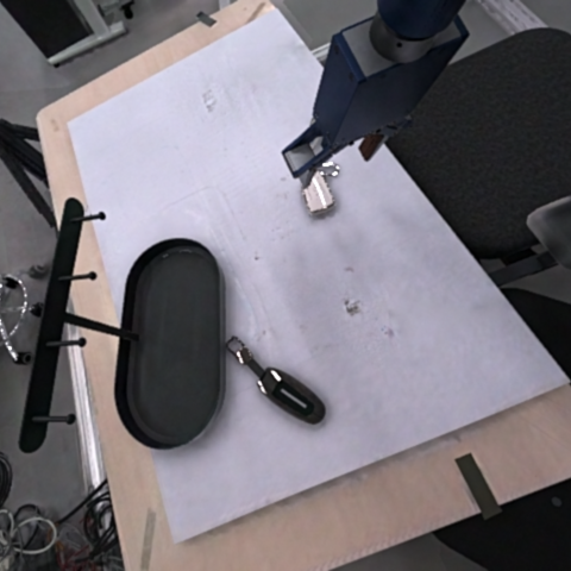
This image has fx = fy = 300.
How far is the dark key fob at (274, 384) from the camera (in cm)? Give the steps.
Actual size ≈ 14.2 cm
Edge pixels: (231, 354), (323, 418)
Size in pixels = √((323 − 231)² + (418 − 354)²) = 112 px
Depth = focal length × actual size / size in pixels = 300 × 14.2 / 112 = 38.0 cm
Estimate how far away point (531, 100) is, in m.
0.65
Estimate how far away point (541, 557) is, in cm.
48.0
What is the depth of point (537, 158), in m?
0.61
